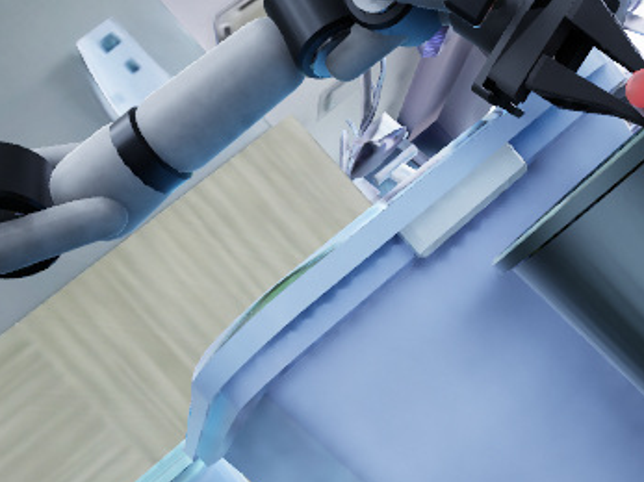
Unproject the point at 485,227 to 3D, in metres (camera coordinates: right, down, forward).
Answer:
(0.121, -0.010, 0.587)

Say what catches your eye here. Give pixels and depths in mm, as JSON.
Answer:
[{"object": "light blue storage box lid", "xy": [286, 297], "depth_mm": 500}]

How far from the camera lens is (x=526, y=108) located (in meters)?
0.580

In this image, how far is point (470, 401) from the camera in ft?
1.801

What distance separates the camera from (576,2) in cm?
45.5

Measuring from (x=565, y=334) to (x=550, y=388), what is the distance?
1.72 inches

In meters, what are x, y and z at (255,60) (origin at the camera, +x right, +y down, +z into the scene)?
(-0.043, -0.121, 0.578)

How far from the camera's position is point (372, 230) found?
1.721ft

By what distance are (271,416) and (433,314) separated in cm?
13.8

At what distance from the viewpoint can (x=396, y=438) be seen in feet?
1.733

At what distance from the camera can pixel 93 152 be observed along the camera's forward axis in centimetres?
61.8

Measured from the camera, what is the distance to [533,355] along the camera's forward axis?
57.1cm

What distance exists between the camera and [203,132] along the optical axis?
59.9 cm

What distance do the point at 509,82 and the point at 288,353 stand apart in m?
0.212
